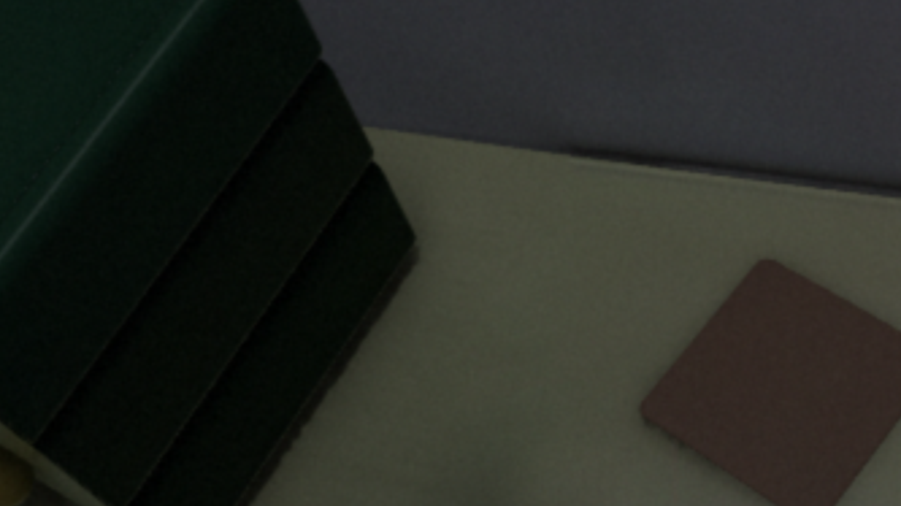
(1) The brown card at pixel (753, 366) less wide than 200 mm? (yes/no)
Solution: Yes.
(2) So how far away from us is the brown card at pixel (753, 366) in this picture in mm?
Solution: 646 mm.
